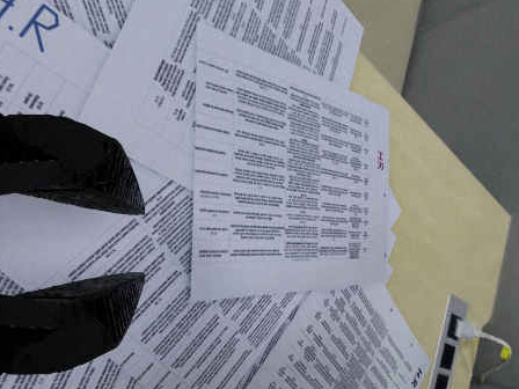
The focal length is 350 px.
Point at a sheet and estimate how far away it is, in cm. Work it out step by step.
Location: (293, 221)
Opposite edges: (288, 292), (294, 65)
Size in pixels = sqrt((294 - 288)^2 + (292 - 65)^2) = 227 px
Physical size: about 20.7 cm
Depth = focal length * physical size / size in pixels = 350 * 20.7 / 227 = 31.9 cm
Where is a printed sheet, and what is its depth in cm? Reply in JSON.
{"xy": [156, 41], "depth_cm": 24.5}
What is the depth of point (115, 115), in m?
0.230
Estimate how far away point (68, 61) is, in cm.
21.6
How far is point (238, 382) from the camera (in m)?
0.299
